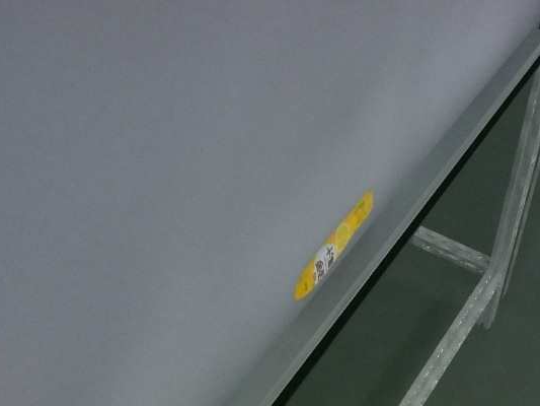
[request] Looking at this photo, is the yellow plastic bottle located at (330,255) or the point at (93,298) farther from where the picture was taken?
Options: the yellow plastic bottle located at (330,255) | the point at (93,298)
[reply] the yellow plastic bottle located at (330,255)
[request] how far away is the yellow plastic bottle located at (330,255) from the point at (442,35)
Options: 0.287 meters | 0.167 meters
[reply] 0.287 meters
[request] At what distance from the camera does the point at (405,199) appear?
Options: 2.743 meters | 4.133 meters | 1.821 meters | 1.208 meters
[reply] 1.208 meters
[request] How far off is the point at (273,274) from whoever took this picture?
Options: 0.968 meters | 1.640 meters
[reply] 0.968 meters
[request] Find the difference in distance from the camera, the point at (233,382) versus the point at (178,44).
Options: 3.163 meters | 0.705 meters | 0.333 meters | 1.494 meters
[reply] 0.333 meters
